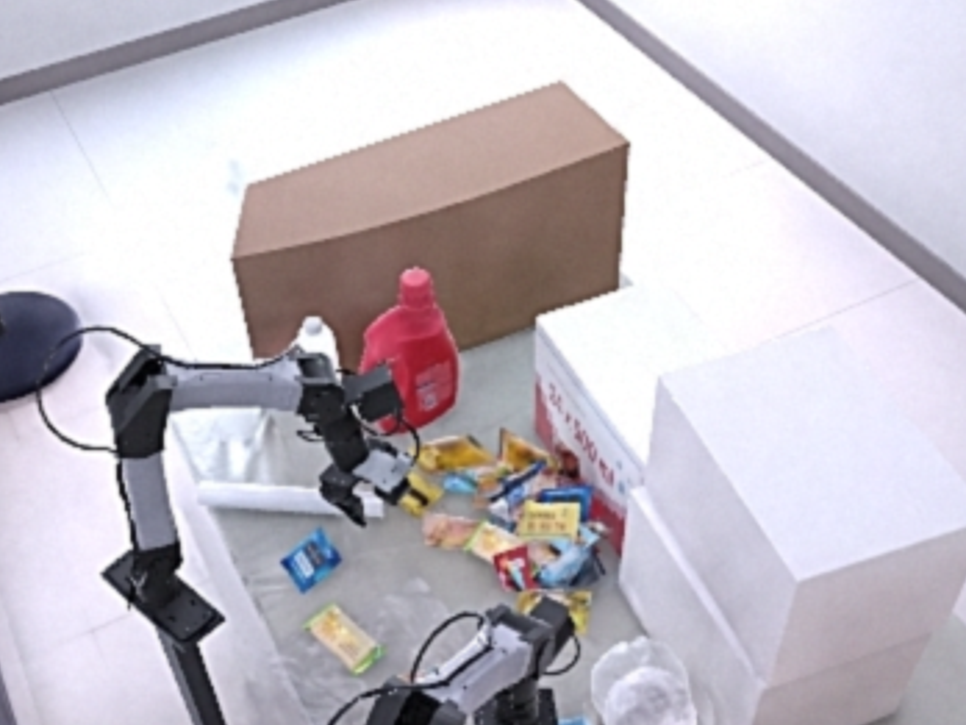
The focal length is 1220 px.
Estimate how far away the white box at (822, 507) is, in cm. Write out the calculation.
Actual size ≈ 41.0 cm
Endpoints: (728, 353), (904, 641)
Apparent size = √((904 − 728)² + (641 − 353)²) = 338 px
Depth = focal length × actual size ÷ apparent size = 1220 × 41.0 ÷ 338 = 148.0 cm
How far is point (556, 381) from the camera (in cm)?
189.0
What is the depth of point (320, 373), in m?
1.641
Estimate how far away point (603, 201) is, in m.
2.117
